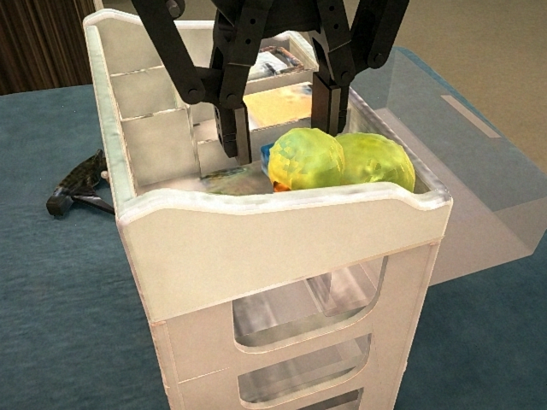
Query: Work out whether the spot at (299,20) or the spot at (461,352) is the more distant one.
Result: spot at (461,352)
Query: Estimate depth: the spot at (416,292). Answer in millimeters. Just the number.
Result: 279
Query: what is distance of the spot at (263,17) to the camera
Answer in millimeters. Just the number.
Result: 219
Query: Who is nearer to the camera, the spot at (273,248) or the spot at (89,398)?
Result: spot at (273,248)
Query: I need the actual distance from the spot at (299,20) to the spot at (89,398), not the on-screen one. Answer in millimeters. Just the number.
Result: 328
